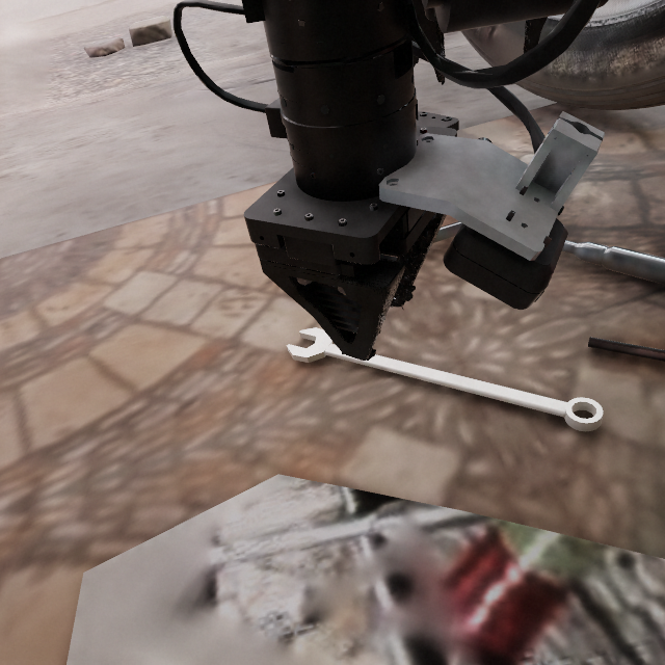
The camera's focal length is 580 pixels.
[request] Give me the direct distance from the silver wrench at pixel (x=320, y=337) to point (x=330, y=238). Report lengths in m. Leave out the unit.
[reply] 0.190
[request] Looking at this photo, what's the depth of the silver wrench at pixel (x=320, y=337)? Report lengths in m. Leave out the unit.
[reply] 0.418
[request] Quick one: depth of point (x=599, y=592)? Report lengths in m. Leave out the unit.
[reply] 0.251
[request] How far from the camera would you say point (x=330, y=238) is? Report lengths in m. Leave out the unit.
[reply] 0.233
[request] Please report the distance between the lens and point (x=278, y=229). Report lengths in m. Leave out the unit.
[reply] 0.244
[request] Tell me which of point (x=490, y=84) and point (x=92, y=613) is more distant from the lens.
[reply] point (x=92, y=613)
[request] Distance of point (x=530, y=186) from the lens? Report lengths in m. Leave out the unit.
[reply] 0.239
